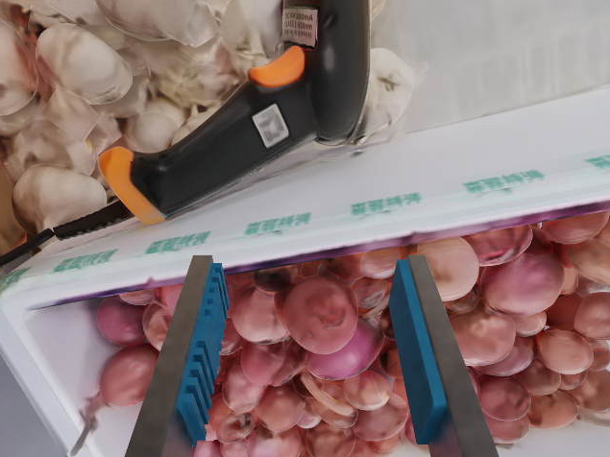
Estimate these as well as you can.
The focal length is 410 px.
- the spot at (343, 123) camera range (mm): 231
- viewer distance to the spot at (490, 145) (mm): 227
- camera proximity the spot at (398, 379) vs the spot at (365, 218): spot at (365, 218)
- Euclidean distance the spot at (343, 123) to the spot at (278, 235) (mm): 83
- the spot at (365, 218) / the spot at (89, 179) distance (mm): 188
